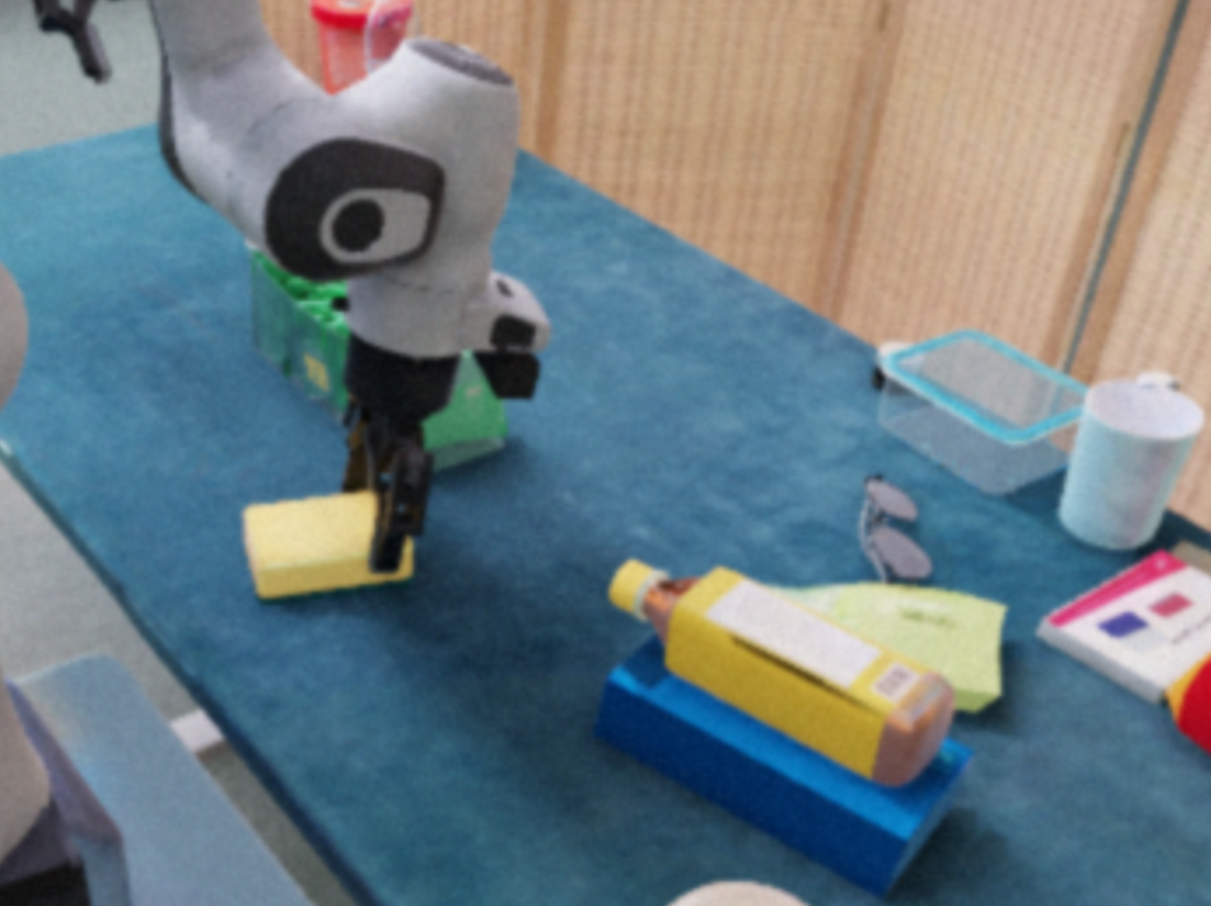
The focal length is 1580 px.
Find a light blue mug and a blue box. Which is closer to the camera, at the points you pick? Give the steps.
Light blue mug: pixel (1135, 473), depth ≈ 110.6 cm
Blue box: pixel (771, 774), depth ≈ 89.8 cm
Depths: 89.8 < 110.6
Closer to the camera: blue box
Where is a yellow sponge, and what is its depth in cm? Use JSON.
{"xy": [320, 561], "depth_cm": 107.5}
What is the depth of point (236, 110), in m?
0.909
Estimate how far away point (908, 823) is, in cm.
86.2
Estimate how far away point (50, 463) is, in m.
1.222
